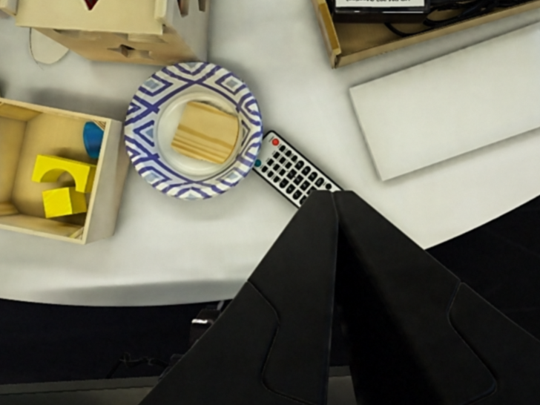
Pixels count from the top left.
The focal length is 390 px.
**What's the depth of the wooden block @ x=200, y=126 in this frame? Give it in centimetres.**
around 44.8 centimetres

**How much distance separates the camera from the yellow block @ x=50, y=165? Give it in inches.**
around 17.3 inches

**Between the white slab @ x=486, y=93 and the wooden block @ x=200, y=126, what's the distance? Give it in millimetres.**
around 331 millimetres

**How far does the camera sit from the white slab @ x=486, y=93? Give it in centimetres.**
around 41.9 centimetres

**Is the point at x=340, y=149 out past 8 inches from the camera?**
yep

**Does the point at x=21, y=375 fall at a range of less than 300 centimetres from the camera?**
yep

